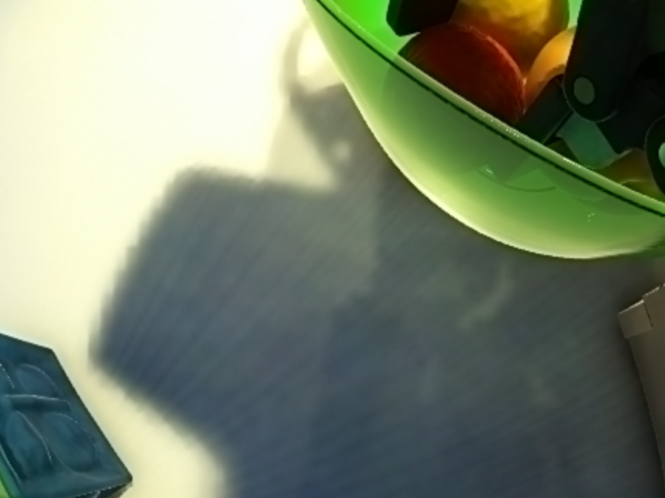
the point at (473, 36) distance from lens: 11 centimeters
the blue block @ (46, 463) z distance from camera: 8 centimeters
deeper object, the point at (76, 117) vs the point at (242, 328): The point at (76, 117)
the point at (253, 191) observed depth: 14 centimeters
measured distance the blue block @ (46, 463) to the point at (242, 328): 7 centimeters
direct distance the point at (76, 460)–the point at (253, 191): 10 centimeters
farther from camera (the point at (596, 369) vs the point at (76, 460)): The point at (596, 369)
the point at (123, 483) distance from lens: 10 centimeters
